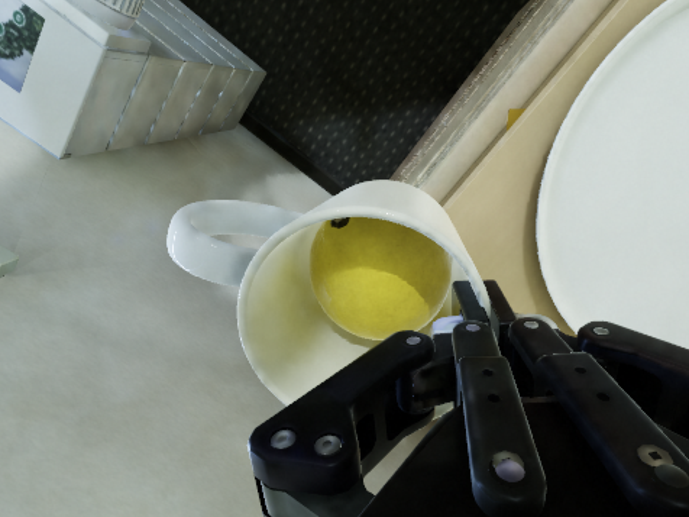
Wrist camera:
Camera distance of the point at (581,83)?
0.251 m.
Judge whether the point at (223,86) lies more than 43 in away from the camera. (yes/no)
No.
